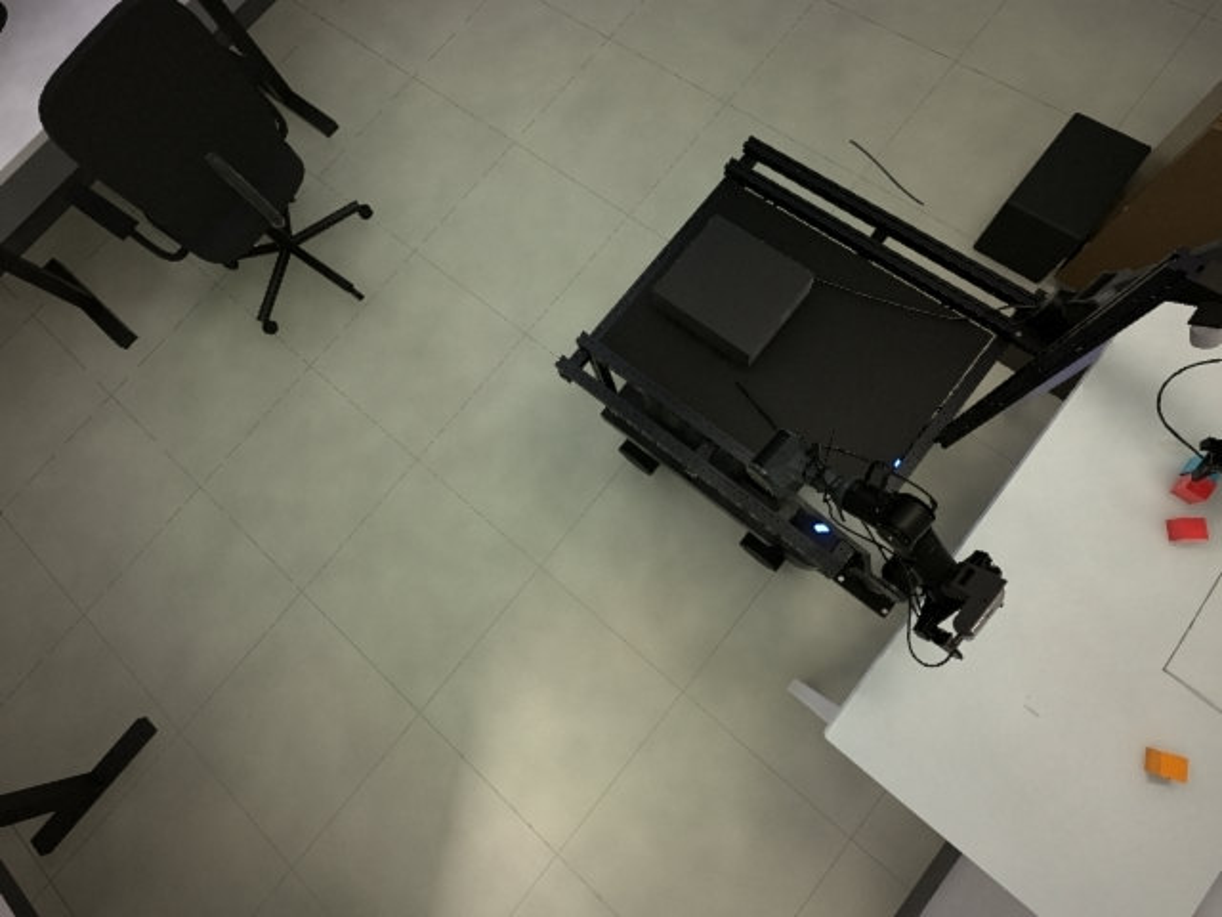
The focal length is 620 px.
Prompt: Check whether the width of the black case near [1064, 178] is under 0.2 m. (Y/N)
Response: N

Prompt: Check whether the width of the box near [724, 300] is under 0.15 m. (Y/N)
Response: N

Prompt: depth check: the black case near [1064, 178] vs the box near [724, 300], which is farther
Answer in a sentence.
Response: My answer is the black case.

